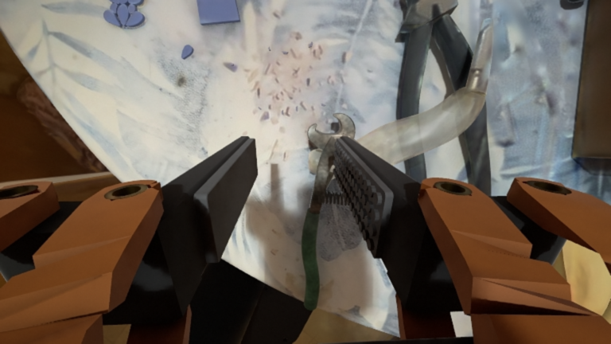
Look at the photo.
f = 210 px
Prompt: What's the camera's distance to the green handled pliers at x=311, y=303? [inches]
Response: 7.7

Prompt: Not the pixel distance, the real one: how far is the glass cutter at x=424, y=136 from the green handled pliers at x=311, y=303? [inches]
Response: 7.0

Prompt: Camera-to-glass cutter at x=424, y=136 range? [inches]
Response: 6.0

